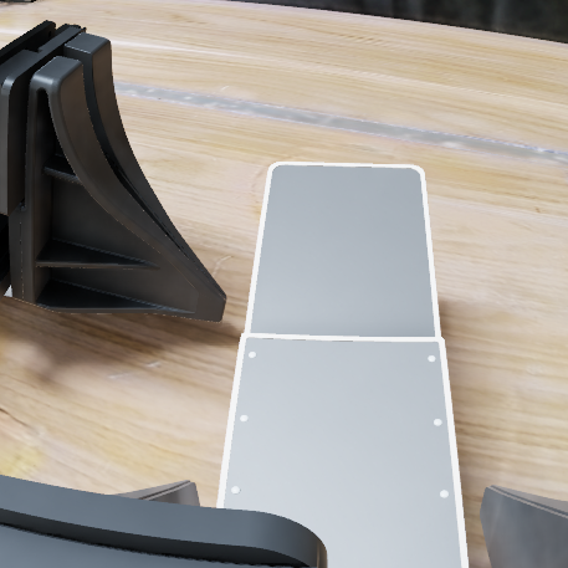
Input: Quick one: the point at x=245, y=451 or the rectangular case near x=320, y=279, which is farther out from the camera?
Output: That's the rectangular case near x=320, y=279.
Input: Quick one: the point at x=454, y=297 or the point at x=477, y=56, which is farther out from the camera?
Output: That's the point at x=477, y=56.
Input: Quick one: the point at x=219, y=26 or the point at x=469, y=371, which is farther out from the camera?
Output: That's the point at x=219, y=26.
